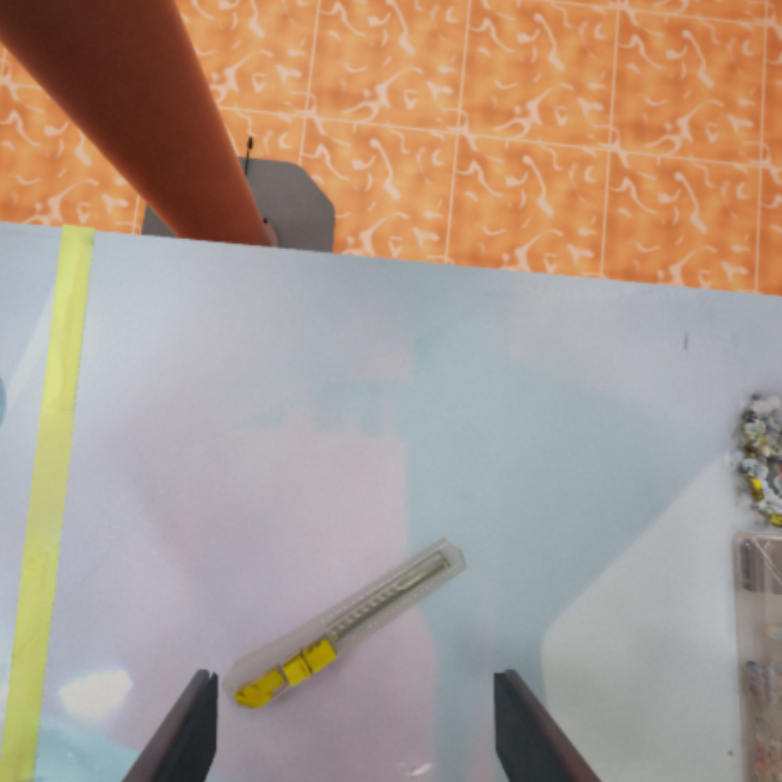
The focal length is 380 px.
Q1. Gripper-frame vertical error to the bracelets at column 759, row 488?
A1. Relative to where the jaws point in the wrist view, the bracelets at column 759, row 488 are 1.9 inches up.

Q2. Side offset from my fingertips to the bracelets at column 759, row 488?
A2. The sideways correction needed to align the end effector with the bracelets at column 759, row 488 is 8.2 inches right.

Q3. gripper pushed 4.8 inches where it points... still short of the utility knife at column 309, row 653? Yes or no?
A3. no

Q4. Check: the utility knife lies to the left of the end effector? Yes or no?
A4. yes

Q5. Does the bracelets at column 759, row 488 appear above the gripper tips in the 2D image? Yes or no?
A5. Yes.

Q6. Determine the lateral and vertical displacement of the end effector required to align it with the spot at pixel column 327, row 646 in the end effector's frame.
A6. To line the gripper up with the spot at pixel column 327, row 646 in its own frame, it should move 0.5 inches left and 1.1 inches down.

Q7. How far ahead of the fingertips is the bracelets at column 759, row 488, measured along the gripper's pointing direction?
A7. In the gripper's forward direction, the gap from the tips to the bracelets at column 759, row 488 measures 3.2 inches.

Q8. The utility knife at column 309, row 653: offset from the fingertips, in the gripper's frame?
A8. In the gripper's own frame, the offset from the fingertips to the utility knife at column 309, row 653 is 0.8 inches left, 1.2 inches down and 3.1 inches forward.

